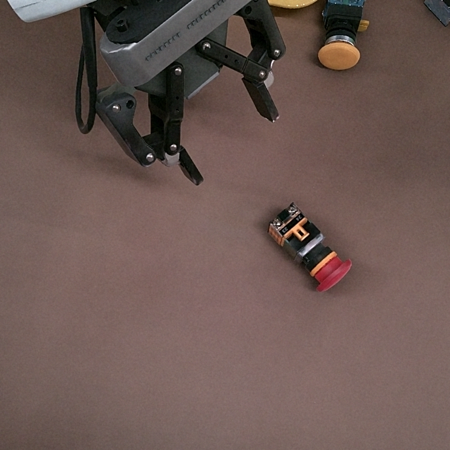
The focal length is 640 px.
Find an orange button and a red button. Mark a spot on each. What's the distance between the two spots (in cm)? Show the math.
Orange button: at (344, 36), depth ~ 59.9 cm
Red button: at (292, 235), depth ~ 55.3 cm
Offset in the image plane ~ 19.4 cm
Depth offset = 59.9 - 55.3 = 4.6 cm
Straight-line distance = sqrt(offset in the image plane**2 + depth offset**2) = sqrt(19.4**2 + 4.6**2) = 19.9 cm
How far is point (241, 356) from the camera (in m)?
0.558
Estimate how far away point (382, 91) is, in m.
0.621
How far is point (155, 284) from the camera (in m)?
0.575
